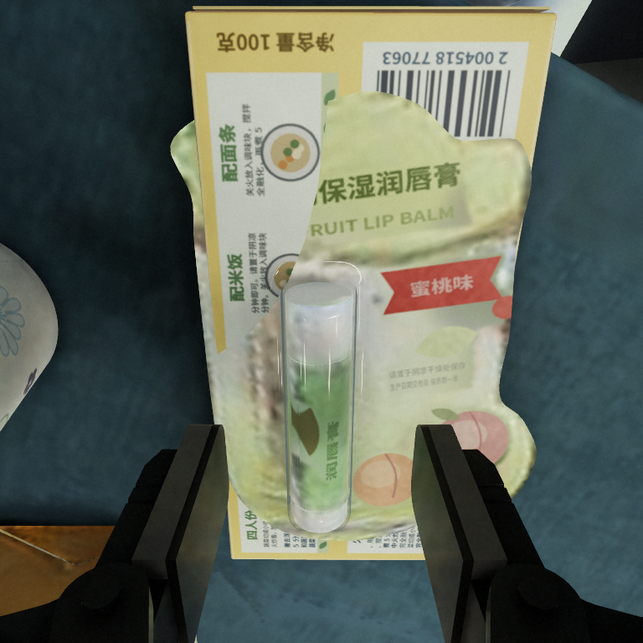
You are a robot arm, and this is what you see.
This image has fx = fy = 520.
Q: Give the straight-line distance between the yellow flat box at <254, 82> and the tool tip. (Unit: centimeters)
A: 8.4
Q: How far sideways, vertically and forward or back is the green lip balm pack from the tool tip, in centimeters? Positive means right and down and forward.
A: [1.2, -3.7, 3.3]
Q: Where does the point at <473, 316> sit laterally compared with the fingertips, in centimeters? Positive means right.
A: 3.9
Q: How should I move — left/right, up/down — so the gripper aims at the point at <420, 140>, in centimeters? Positive means right and down.
A: [2.2, -6.4]
Q: is the point at <562, 343> left of the jaws
A: no
Q: If we only count the gripper's forward direction, how far is the point at <562, 343> from the fingertips, in centimeters?
A: 5.5
Q: Looking at the wrist camera feed, what's the up/down separation between the point at <562, 343> and the gripper's pointing line, in centimeters? Use signs: + is down.
A: -0.3
Q: 2 cm forward along the gripper axis — would that still leave it short of the point at <420, 140>?
A: yes
